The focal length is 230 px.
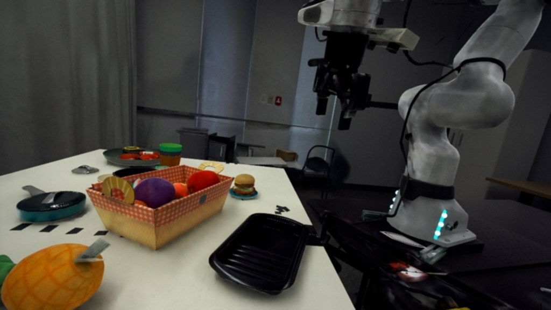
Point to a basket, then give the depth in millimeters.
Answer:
(116,196), 499 millimeters

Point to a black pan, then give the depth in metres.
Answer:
(272, 246), 0.505 metres

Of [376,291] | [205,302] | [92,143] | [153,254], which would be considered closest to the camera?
[205,302]

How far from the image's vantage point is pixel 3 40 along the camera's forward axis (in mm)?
1061

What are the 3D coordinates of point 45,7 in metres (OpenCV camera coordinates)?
(-1.249, -0.802, 1.244)

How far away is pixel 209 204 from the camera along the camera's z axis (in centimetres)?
55.6

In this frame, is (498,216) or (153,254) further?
(498,216)

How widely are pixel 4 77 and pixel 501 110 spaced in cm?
185.5

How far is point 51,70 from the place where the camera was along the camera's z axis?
131.8 centimetres

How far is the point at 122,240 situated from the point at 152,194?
10.5cm

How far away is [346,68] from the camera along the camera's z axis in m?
0.394

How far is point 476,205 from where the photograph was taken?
1040 mm

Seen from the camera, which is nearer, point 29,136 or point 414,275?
point 414,275

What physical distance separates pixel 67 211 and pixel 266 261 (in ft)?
1.463

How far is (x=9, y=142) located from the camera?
44.68 inches

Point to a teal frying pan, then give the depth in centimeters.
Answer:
[69,211], 50.3 centimeters

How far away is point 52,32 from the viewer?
129.8 centimetres

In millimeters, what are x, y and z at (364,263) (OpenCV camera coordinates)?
(206, 251, 529)

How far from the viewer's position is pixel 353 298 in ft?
4.615

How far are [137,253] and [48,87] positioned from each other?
1489 mm
